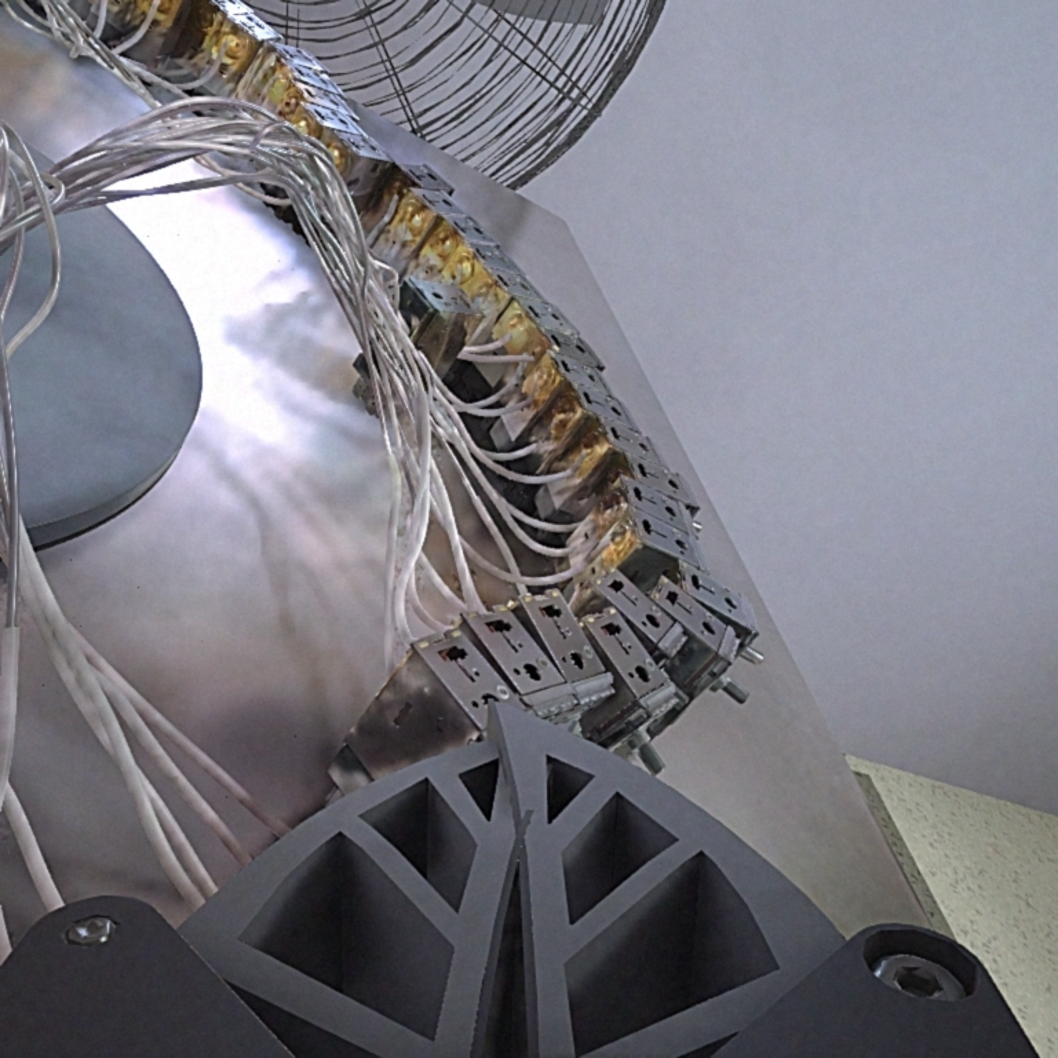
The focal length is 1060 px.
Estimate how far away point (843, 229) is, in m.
1.57
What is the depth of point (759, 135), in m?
1.44
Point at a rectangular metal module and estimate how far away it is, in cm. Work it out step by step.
Position in the image: (554, 447)
Edges: (522, 443), (621, 401)
Apparent size = sqrt((621 - 522)**2 + (443 - 401)**2) = 108 px
Actual size ~ 5.3 cm
Distance = focal length * actual size / apparent size = 1060 * 5.3 / 108 = 52.0 cm
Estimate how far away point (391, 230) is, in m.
0.59
